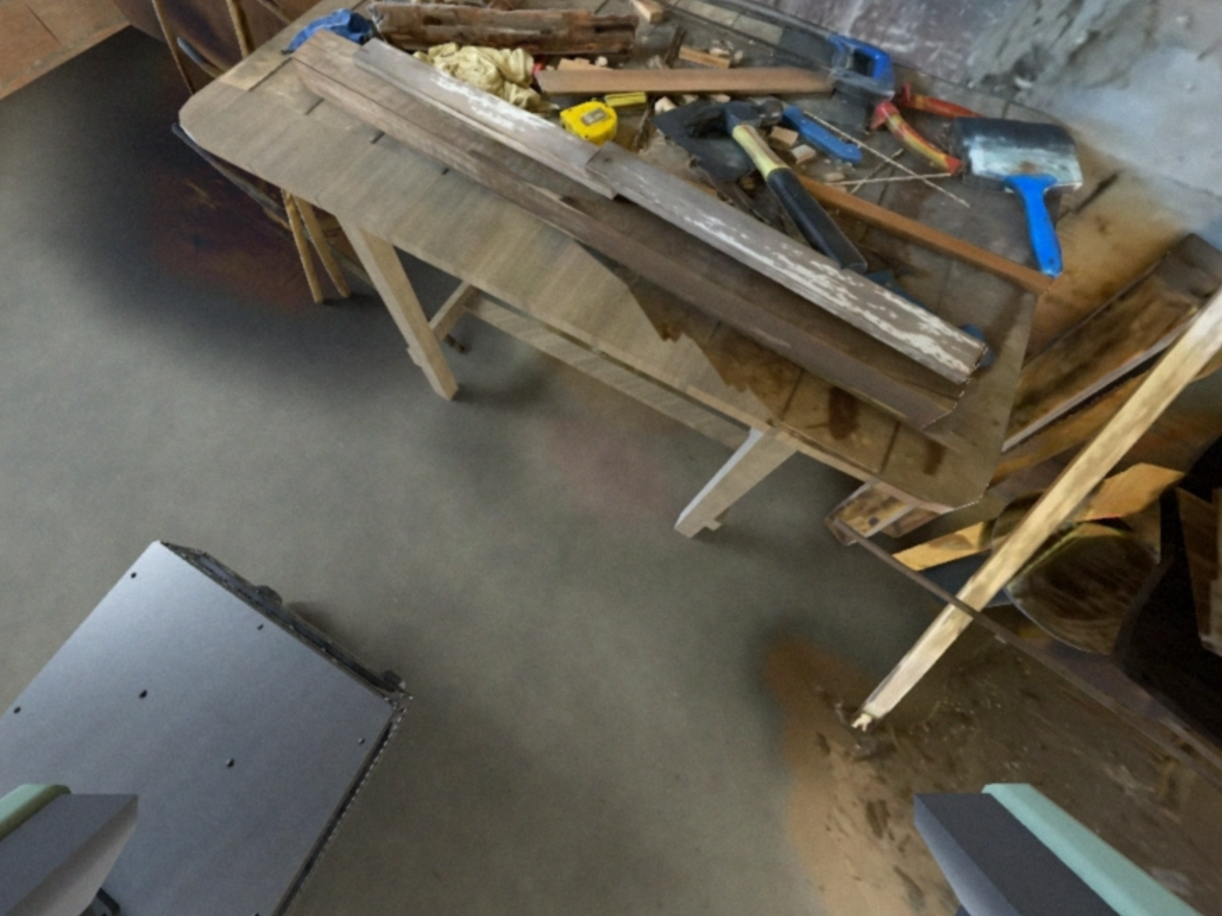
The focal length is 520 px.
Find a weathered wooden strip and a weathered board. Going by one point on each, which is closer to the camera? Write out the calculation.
Weathered wooden strip: pixel (682, 207), depth ≈ 50.9 cm
Weathered board: pixel (436, 138), depth ≈ 60.0 cm
Depths: 50.9 < 60.0
Closer to the camera: weathered wooden strip
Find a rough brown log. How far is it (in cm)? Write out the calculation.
Location: (514, 27)
Edge pixels: (377, 27), (635, 38)
Size in pixels = sqrt((635 - 377)^2 + (38 - 27)^2) = 258 px
True size ≈ 33.9 cm
Distance from the camera = focal length * true size / size in pixels = 520 * 33.9 / 258 = 68.3 cm
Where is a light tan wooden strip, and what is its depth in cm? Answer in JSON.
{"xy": [1137, 404], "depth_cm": 69.4}
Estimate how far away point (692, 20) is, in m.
0.763
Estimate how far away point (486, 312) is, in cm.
133.7
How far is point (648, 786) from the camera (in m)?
1.068
